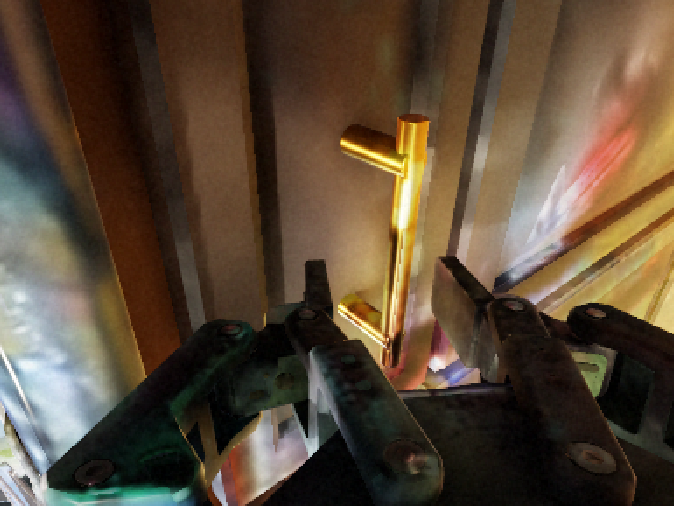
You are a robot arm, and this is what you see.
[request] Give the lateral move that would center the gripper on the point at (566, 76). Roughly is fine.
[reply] right 12cm
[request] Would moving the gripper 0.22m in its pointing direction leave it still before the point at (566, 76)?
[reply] no
